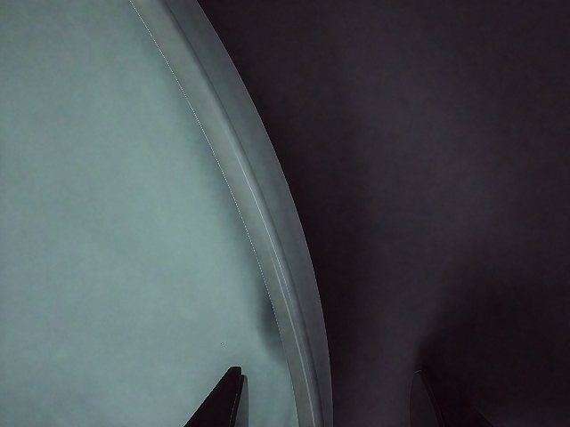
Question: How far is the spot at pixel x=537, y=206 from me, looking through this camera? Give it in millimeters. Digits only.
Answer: 77

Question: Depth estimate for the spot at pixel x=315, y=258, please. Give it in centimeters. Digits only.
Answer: 9.8

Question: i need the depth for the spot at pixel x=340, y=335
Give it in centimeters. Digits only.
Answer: 10.2

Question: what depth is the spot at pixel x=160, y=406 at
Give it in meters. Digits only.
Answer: 0.128

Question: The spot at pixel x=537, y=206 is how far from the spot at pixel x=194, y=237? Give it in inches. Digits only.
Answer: 2.1

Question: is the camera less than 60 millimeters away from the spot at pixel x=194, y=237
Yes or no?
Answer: No.

